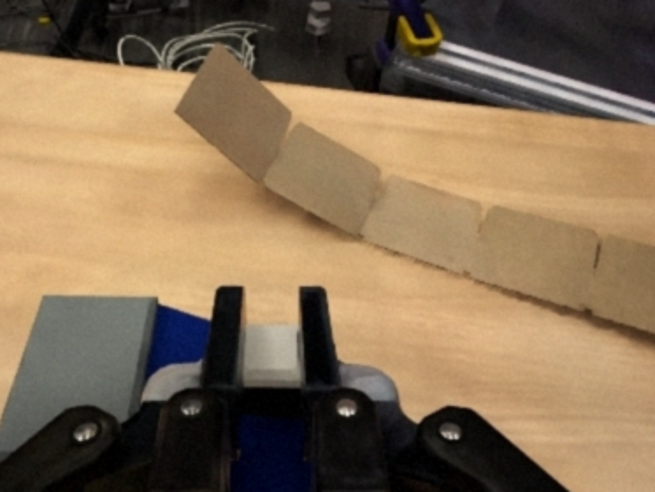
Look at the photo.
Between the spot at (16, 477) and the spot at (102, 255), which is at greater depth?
The spot at (102, 255).
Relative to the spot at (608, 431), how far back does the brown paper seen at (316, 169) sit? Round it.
Approx. 0.04 m.
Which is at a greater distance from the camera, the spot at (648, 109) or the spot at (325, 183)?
The spot at (648, 109).
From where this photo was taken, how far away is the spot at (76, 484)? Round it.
Approx. 0.11 m.
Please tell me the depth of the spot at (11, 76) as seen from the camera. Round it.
Approx. 0.34 m.
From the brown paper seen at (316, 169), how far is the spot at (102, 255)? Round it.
Approx. 0.10 m.
